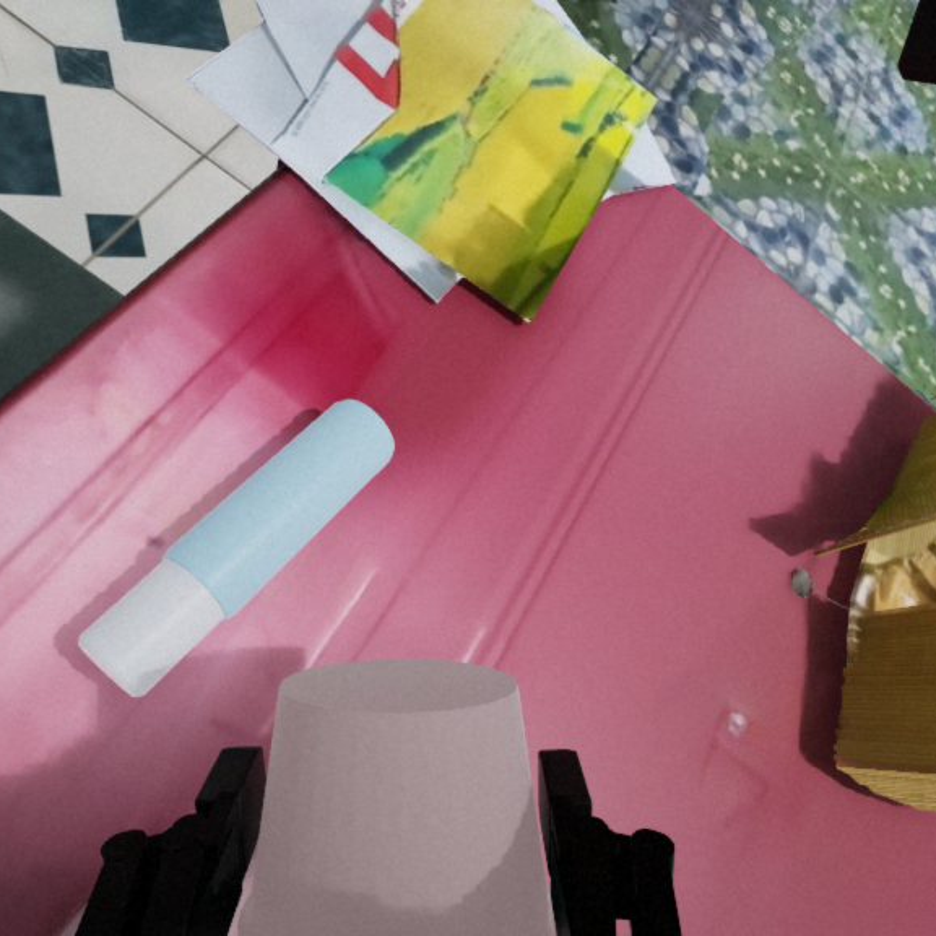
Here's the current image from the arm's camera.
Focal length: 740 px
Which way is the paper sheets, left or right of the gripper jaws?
I'm going with right.

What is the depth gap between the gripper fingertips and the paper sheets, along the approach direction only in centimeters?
Still 20.2 centimetres.

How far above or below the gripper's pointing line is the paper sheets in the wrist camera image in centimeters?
It's 16.1 centimetres up.

